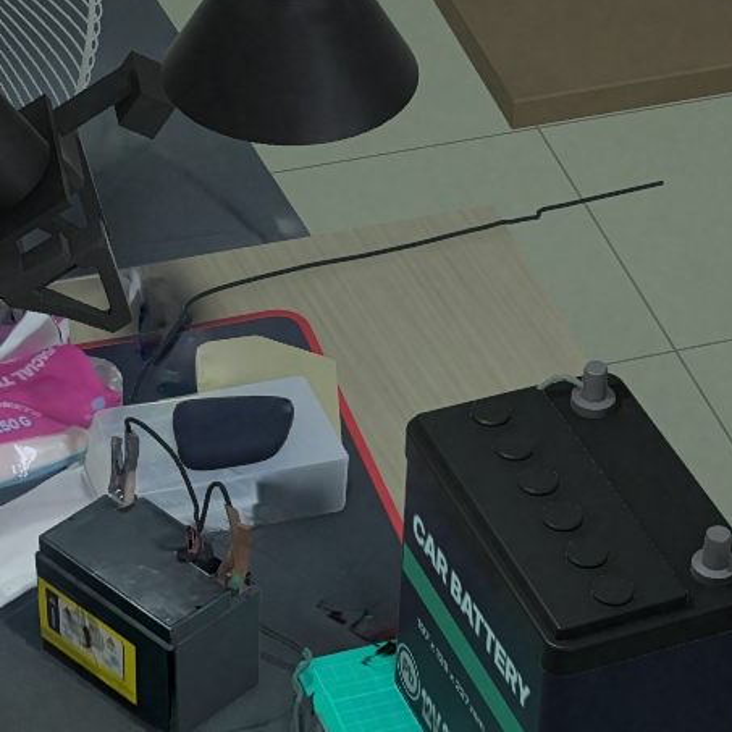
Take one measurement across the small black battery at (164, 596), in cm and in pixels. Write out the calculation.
Actual size: about 13.7 cm
Endpoints: (61, 520), (258, 665)
Size in pixels = sqrt((258 - 61)^2 + (665 - 520)^2) = 245 px
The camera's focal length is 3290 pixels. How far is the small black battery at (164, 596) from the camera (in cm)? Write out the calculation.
Distance = focal length * actual size / size in pixels = 3290 * 13.7 / 245 = 184.0 cm
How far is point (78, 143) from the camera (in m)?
1.874
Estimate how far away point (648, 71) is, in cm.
252.6
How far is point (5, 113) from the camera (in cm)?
179.0
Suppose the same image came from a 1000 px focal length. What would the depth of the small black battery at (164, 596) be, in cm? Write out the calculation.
Distance = focal length * actual size / size in pixels = 1000 * 13.7 / 245 = 55.9 cm
